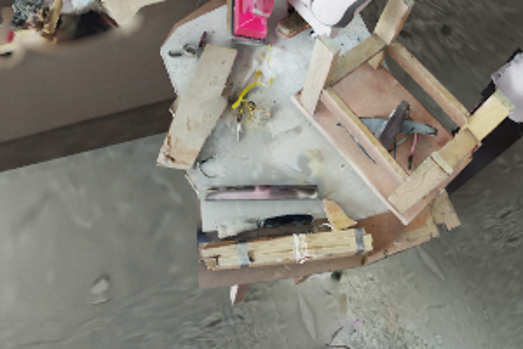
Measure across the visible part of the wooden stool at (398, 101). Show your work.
Real span ~ 35.3 cm
Edge pixels: (348, 50), (463, 168)
Apparent span = sqrt((463 - 348)**2 + (168 - 50)**2) = 165 px
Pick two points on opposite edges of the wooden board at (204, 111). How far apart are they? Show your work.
Real span ~ 10.9 cm
Edge pixels: (178, 96), (219, 120)
Apparent span = sqrt((219 - 178)**2 + (120 - 96)**2) = 48 px
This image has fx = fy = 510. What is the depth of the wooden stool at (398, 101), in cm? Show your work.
Distance from the camera = focal length * real span / apparent span = 510 * 35.3 / 165 = 109.1 cm
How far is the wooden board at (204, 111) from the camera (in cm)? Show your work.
Distance from the camera = focal length * real span / apparent span = 510 * 10.9 / 48 = 115.8 cm
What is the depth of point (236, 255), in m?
0.94
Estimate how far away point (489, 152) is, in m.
1.32
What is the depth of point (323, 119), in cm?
112.7
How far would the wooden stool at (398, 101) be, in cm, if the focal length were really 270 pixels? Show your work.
Distance from the camera = focal length * real span / apparent span = 270 * 35.3 / 165 = 57.8 cm
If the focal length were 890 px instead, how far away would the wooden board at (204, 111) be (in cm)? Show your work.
Distance from the camera = focal length * real span / apparent span = 890 * 10.9 / 48 = 202.1 cm
